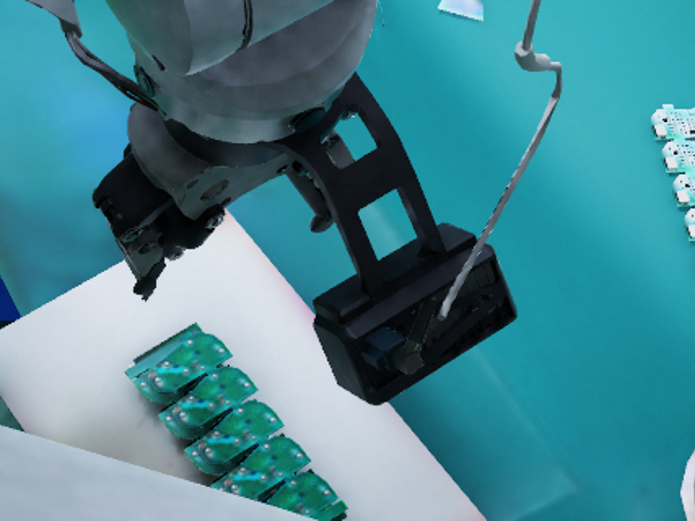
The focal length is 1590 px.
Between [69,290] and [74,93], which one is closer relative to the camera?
[69,290]

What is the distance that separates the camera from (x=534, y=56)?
0.468 m

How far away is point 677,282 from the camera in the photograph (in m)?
0.758

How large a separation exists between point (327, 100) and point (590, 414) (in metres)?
0.256

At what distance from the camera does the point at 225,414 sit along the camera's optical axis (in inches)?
27.41

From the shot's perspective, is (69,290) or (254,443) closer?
(254,443)

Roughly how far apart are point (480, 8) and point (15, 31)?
246mm

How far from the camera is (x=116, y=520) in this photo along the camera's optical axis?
0.477 feet

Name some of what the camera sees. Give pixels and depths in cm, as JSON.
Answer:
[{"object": "green circuit board panel", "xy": [280, 464], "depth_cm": 67.8}]

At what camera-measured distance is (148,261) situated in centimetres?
64.0

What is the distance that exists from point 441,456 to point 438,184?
14.9cm

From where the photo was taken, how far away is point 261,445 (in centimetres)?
68.3

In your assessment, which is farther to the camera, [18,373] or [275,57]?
[18,373]

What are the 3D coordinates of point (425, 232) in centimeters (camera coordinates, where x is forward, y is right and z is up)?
(55.8, 2.7, 1.0)

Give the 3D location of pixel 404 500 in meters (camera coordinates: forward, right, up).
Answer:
(0.687, 0.025, -0.104)

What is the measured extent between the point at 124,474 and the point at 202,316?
0.579 metres

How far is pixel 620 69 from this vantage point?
0.830 meters

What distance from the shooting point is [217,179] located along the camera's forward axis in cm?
58.1
